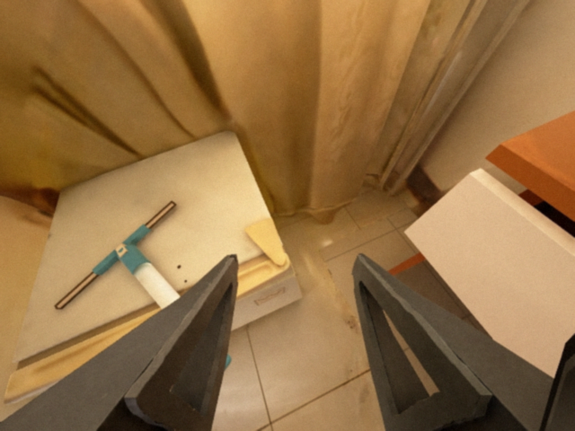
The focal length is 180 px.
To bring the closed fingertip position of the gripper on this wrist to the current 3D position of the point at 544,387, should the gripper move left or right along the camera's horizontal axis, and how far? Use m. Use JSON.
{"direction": "right", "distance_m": 0.048}

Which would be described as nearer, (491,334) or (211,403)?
(211,403)

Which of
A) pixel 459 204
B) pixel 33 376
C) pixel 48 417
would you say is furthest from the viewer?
pixel 33 376

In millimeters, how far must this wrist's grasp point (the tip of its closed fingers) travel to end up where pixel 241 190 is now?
332

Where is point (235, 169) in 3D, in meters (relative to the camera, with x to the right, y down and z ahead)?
(-0.123, -0.110, 0.439)

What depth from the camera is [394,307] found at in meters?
0.063

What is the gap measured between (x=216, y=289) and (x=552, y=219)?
496 mm

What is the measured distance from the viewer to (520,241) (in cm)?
16.1

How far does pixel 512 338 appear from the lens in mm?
201

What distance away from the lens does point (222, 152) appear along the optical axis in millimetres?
472

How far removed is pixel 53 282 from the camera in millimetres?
346

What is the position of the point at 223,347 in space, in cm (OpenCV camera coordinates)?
(-2.8, 5.7, 8.0)

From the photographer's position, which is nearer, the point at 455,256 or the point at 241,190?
the point at 455,256

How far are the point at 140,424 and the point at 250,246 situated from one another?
0.994 feet

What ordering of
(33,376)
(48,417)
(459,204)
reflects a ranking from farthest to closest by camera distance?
1. (33,376)
2. (459,204)
3. (48,417)

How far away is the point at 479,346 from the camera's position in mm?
46

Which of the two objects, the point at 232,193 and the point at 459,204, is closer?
the point at 459,204

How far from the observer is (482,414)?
0.038 meters

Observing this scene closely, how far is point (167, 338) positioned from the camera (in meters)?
0.049

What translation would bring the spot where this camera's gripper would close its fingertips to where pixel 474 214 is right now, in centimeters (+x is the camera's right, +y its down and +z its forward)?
(18.5, -2.8, 8.4)

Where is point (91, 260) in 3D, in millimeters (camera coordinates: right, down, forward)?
(-382, 88, 360)

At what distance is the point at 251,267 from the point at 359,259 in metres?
0.266

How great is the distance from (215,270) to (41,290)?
0.505 metres

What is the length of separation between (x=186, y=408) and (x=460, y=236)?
278mm

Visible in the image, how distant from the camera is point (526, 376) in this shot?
1.55 inches

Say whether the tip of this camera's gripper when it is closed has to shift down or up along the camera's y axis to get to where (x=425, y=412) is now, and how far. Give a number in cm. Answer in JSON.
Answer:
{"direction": "down", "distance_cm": 2.8}

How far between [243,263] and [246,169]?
0.728 feet
